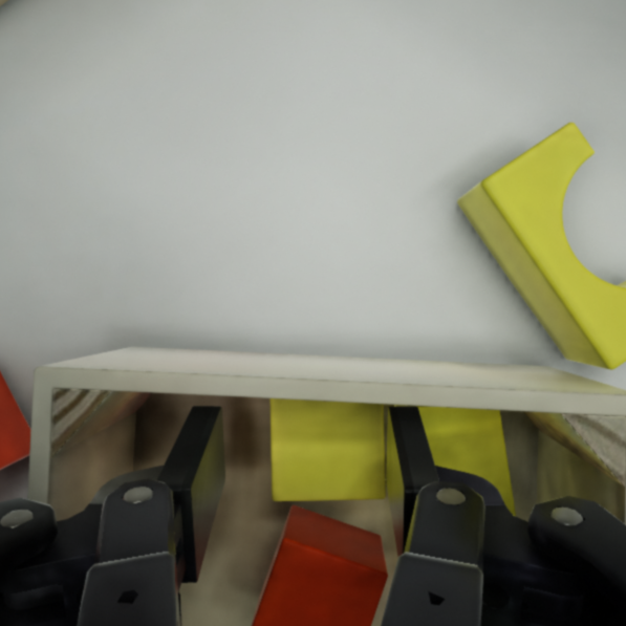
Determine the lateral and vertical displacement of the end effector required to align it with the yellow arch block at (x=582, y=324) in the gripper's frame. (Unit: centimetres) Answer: right: 7.2 and up: 2.7
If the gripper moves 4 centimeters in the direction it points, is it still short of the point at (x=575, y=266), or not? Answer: no
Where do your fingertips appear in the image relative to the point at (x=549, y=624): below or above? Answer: above
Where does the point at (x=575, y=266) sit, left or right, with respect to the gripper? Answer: right
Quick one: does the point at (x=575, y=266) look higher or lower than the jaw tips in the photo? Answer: higher
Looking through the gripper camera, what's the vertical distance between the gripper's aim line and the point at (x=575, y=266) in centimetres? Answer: up: 4.2
